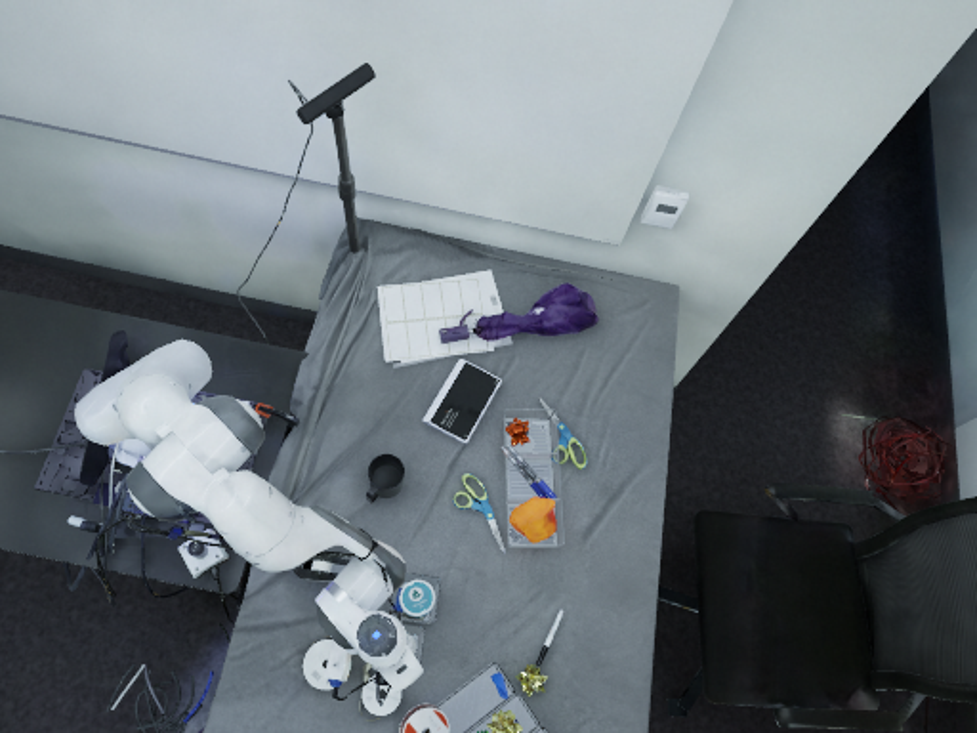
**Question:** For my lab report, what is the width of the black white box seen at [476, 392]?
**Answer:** About 0.12 m

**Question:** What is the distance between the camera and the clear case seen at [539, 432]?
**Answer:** About 1.94 m

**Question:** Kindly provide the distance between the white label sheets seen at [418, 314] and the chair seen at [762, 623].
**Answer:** About 1.22 m

